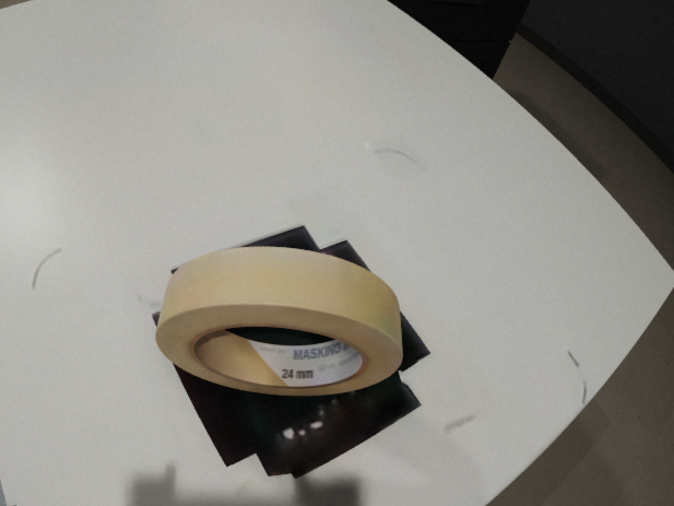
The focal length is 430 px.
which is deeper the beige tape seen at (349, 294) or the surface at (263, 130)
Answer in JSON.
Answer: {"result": "surface at (263, 130)"}
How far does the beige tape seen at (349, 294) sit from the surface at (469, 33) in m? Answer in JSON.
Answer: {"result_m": 1.367}
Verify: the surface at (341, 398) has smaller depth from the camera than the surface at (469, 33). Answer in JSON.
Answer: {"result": true}
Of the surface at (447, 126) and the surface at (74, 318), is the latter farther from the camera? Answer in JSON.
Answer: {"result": false}
